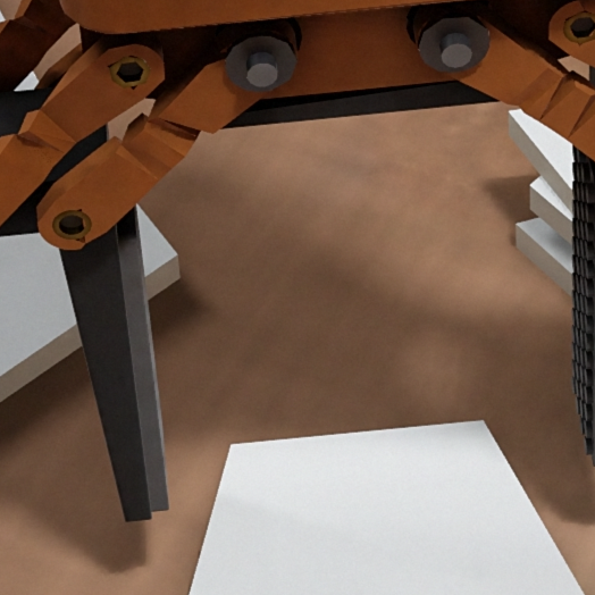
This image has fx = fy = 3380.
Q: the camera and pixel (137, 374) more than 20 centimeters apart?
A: Yep.
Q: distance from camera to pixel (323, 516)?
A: Maybe 57.9 centimeters.
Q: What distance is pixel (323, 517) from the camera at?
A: It's about 57.9 centimeters away.
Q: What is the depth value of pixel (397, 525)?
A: The camera is 57.7 centimeters from pixel (397, 525).
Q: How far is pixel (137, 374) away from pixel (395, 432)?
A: The distance is about 6.8 centimeters.
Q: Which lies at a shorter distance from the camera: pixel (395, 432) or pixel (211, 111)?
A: Pixel (211, 111) is in front.
